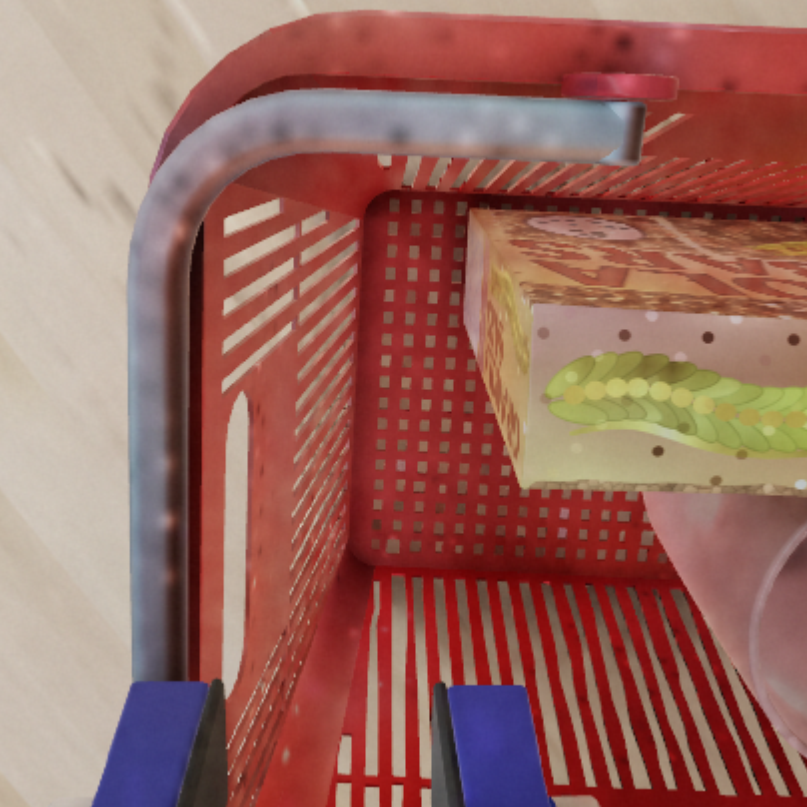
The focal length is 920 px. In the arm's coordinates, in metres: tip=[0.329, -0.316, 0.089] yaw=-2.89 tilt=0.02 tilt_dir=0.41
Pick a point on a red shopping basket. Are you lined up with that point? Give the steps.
Red shopping basket: at (576, 78)
Going straight down, the gripper lands at: (358, 377)
Gap right in the image ≈ 0.034 m
Gap up in the image ≈ 0.086 m
Image right, in the arm's axes = (cos(yaw), sin(yaw)) = (cos(-2.89), sin(-2.89)) = (-0.969, -0.249)
Image up, in the arm's axes = (-sin(yaw), cos(yaw)) = (0.249, -0.969)
Move = gap right × image right + gap up × image up = 0.034 × (-0.969, -0.249) + 0.086 × (0.249, -0.969) = (-0.012, -0.092) m
New position = tip + move = (0.329, -0.316) + (-0.012, -0.092) = (0.317, -0.408) m
Distance to move = √((-0.012)² + (-0.092)²) = 0.093 m
Lined up (within 0.02 m)? 0.093 ≥ 0.02, so no
